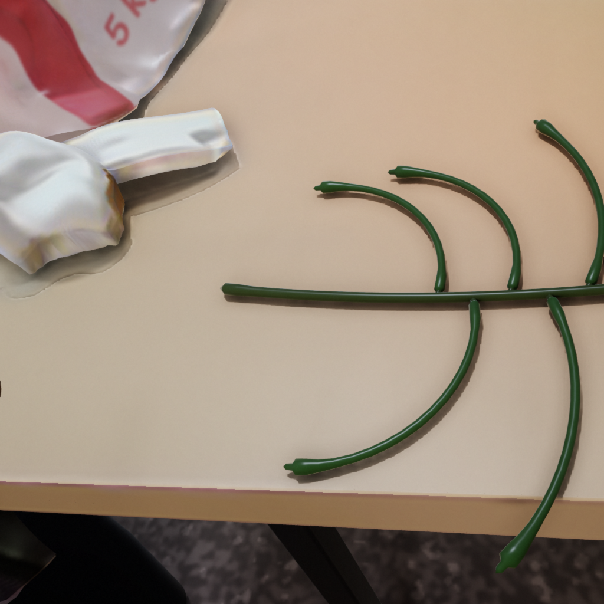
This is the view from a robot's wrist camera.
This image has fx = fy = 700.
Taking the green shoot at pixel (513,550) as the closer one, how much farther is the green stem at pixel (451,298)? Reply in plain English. About 4.0 centimeters.
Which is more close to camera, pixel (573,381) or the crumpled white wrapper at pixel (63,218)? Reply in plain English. I'd say pixel (573,381).
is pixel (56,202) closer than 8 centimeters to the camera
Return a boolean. False
